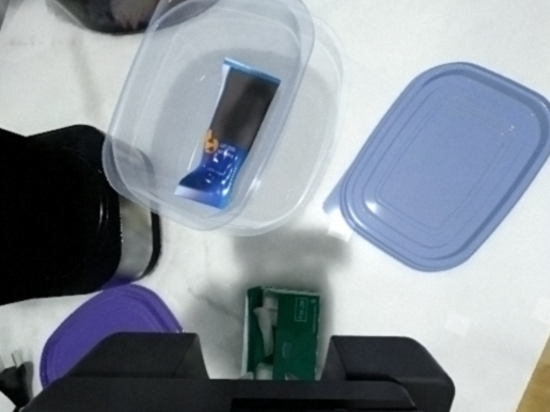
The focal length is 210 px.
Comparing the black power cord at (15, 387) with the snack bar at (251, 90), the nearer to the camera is the snack bar.
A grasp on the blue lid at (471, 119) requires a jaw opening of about 11.6 centimetres.
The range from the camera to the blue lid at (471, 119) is 16.8 centimetres.
